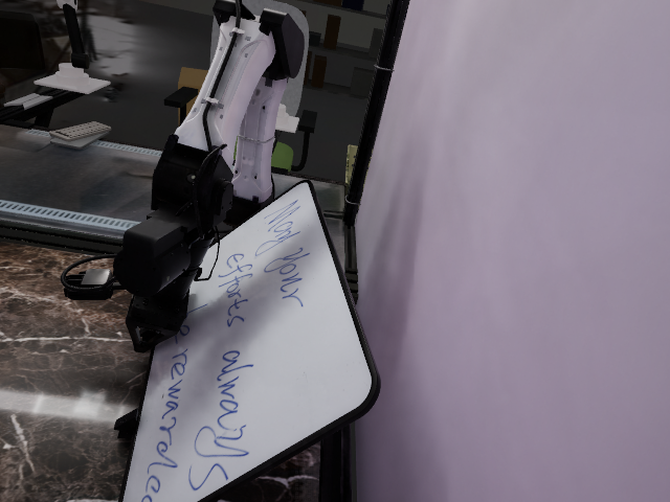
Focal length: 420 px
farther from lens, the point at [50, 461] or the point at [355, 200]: point at [355, 200]
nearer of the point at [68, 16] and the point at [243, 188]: point at [243, 188]
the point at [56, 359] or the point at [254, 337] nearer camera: point at [254, 337]
